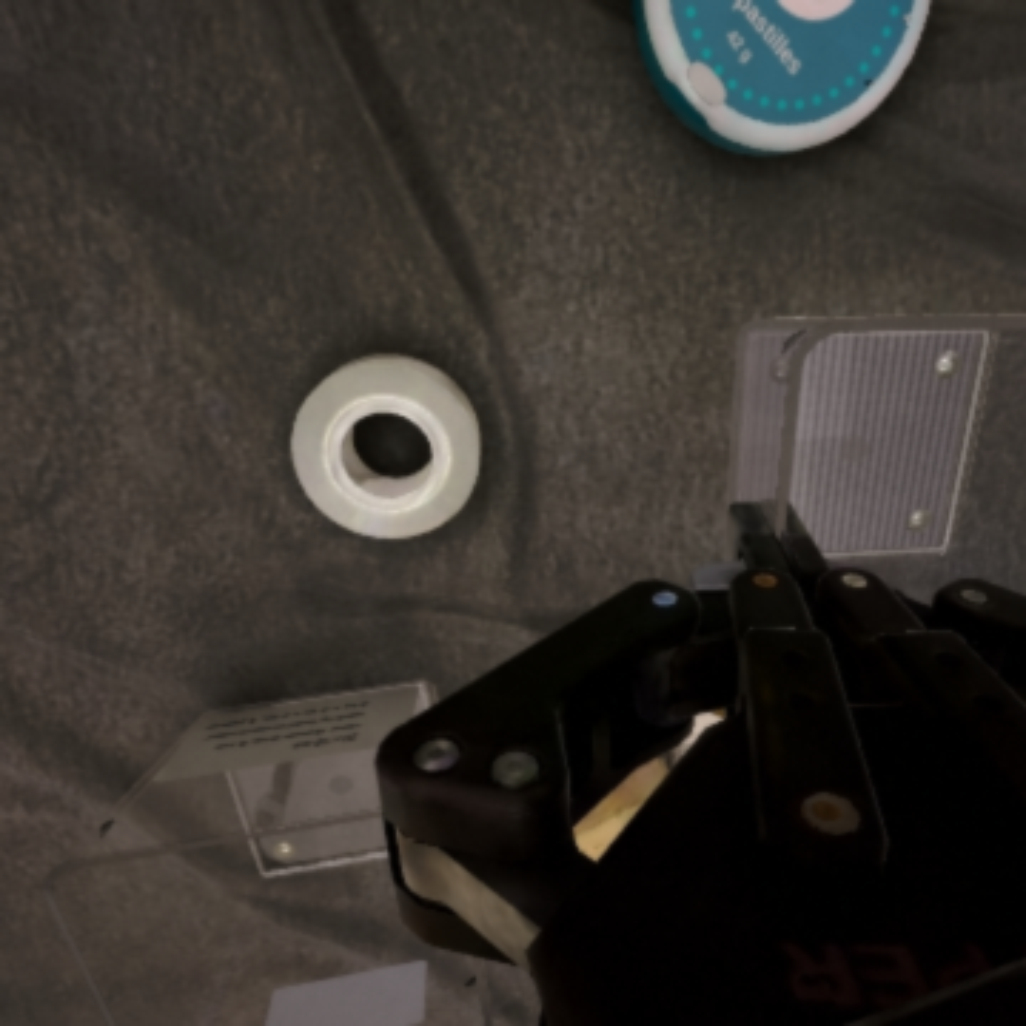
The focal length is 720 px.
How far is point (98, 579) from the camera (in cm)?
22.7
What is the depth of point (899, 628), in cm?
11.1
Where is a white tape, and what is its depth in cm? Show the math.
Position in the image: (357, 494)
Edge pixels: (291, 446), (478, 446)
Span in the image = 478 - 291 = 187 px
Physical span ~ 5.3 cm
Distance = focal length * physical span / span in the image = 720 * 5.3 / 187 = 20.4 cm
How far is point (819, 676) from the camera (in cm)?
9.3
